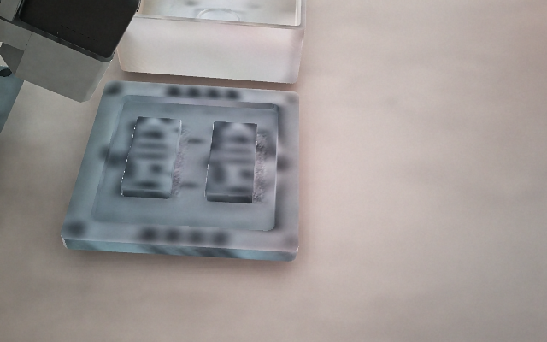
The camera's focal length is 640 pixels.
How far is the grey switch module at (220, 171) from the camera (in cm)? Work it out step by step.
Physical size ≈ 8.3 cm
Edge pixels: (81, 164), (299, 176)
Apparent size = √((299 − 81)² + (176 − 164)²) = 218 px
Distance from the camera = focal length × physical size / apparent size = 640 × 8.3 / 218 = 24.4 cm
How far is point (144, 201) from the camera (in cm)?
23.8
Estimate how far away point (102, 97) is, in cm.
26.9
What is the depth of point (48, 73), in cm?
20.1
